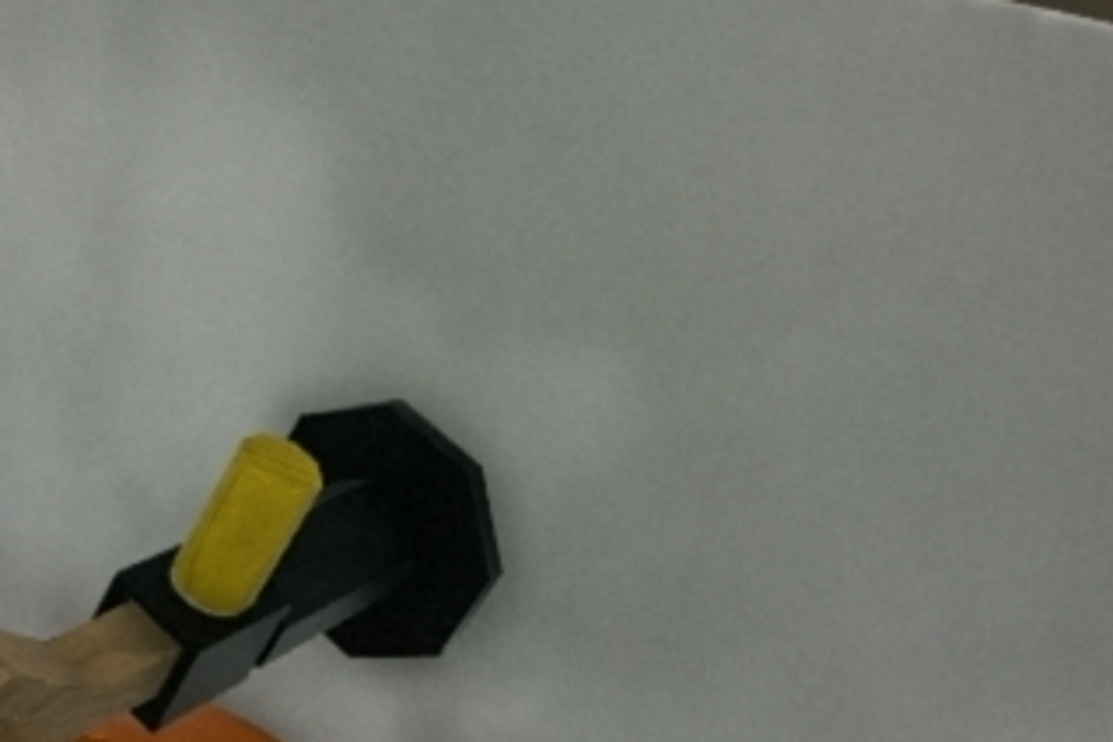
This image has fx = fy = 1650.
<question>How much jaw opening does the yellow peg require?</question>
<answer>0.015 metres</answer>
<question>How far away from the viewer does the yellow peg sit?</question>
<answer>0.262 metres</answer>
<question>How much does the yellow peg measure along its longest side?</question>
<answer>0.031 metres</answer>
